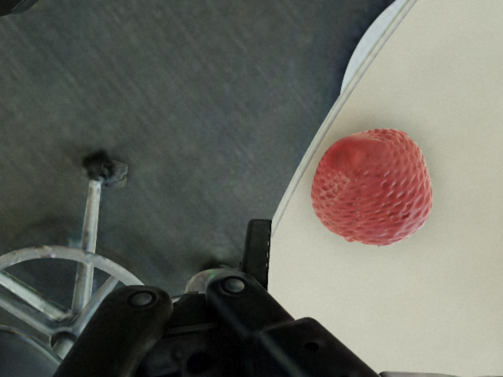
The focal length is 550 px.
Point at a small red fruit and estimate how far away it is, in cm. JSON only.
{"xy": [394, 188], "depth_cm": 18.7}
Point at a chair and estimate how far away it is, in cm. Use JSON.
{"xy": [34, 361], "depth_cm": 87.8}
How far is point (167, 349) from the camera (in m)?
0.11
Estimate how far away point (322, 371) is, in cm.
8.5
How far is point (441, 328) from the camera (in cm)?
26.1
